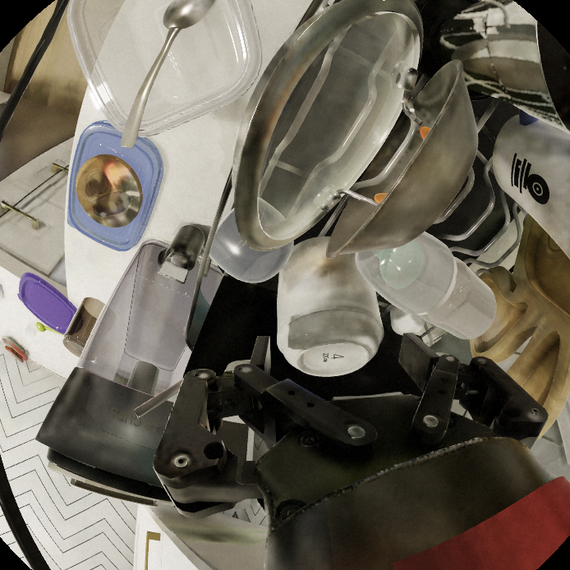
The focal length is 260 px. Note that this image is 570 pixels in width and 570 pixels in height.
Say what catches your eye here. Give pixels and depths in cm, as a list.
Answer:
- round glass kitchenware (326, 93): 6.1 cm
- clear bottle (408, 268): 15.6 cm

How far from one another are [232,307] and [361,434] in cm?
17.4

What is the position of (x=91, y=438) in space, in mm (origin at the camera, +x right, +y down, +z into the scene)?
(-138, 107, 122)

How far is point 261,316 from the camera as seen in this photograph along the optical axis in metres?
0.227

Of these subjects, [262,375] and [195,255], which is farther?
[195,255]

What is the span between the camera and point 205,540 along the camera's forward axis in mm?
302

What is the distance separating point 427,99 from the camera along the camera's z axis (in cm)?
11.6

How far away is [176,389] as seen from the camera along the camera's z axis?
15.4 cm

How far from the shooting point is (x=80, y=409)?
131mm

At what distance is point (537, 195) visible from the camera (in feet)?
0.339

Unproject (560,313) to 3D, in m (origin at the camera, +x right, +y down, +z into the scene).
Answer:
(0.206, 0.018, 0.112)

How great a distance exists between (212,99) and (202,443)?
171 mm

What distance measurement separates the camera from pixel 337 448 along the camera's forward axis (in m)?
0.063

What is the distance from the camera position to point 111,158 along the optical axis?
0.643 ft

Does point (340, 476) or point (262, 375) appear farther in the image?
point (262, 375)

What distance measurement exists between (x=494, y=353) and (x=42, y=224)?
0.867 meters

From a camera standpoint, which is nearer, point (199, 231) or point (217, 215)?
point (217, 215)

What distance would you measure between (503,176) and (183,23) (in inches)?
10.34
